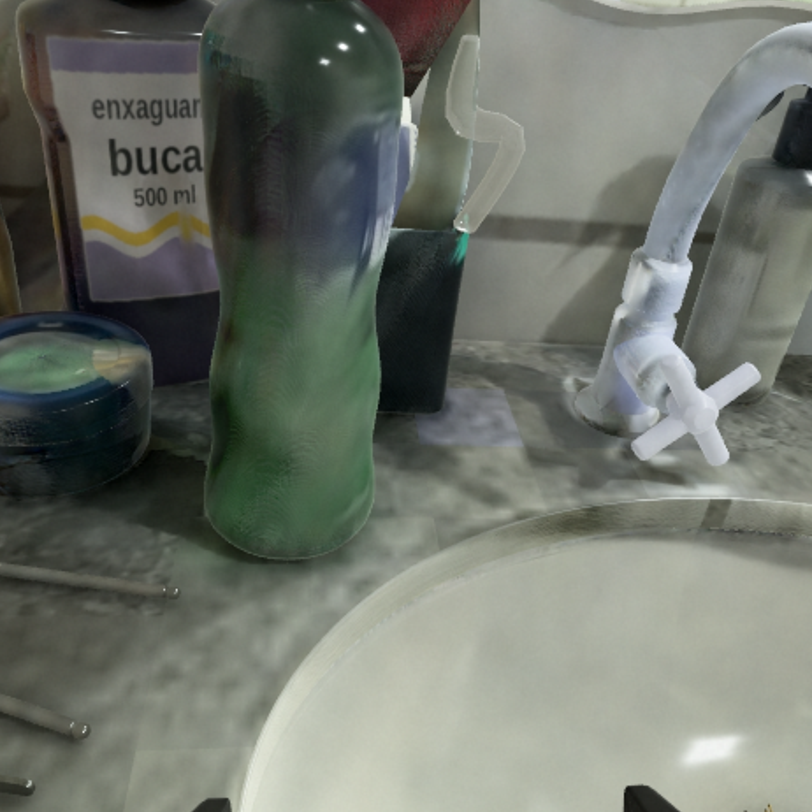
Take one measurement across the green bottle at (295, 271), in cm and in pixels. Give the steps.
Physical size ≈ 5.0 cm
Edge pixels: (216, 271), (381, 271)
Size in the image = 381 - 216 = 165 px
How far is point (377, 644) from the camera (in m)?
0.30
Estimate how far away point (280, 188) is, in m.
0.22
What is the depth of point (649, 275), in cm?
34.7
